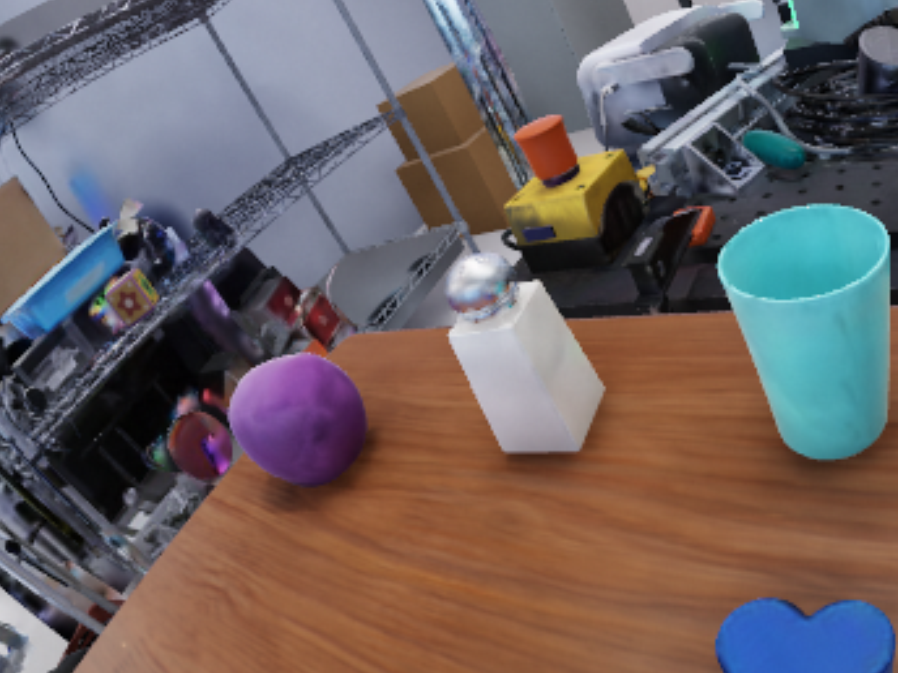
the white shaker physical width - 4.2cm
object length the white shaker - 8.0cm
Euclidean the purple rounded toy at <314, 416>–the white shaker at <528, 358> - 11.0cm
